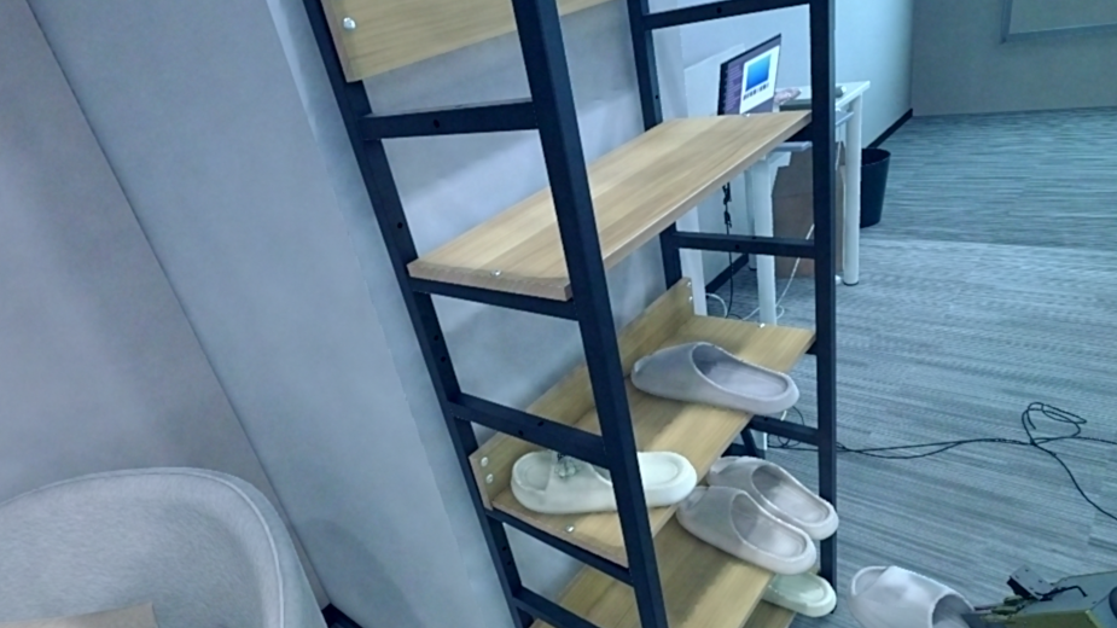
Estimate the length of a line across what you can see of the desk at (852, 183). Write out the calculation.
Physical size ≈ 76.0 cm
Opposite edges: (852, 82), (852, 286)
Apparent size = 286 − 82 = 204 px
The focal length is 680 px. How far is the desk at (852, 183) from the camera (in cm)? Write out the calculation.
Distance from the camera = focal length × physical size / apparent size = 680 × 76.0 / 204 = 253.3 cm
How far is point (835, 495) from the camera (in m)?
1.302
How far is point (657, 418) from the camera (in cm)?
104.3
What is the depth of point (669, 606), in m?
1.190
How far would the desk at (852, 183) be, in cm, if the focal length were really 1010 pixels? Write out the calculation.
Distance from the camera = focal length × physical size / apparent size = 1010 × 76.0 / 204 = 376.3 cm
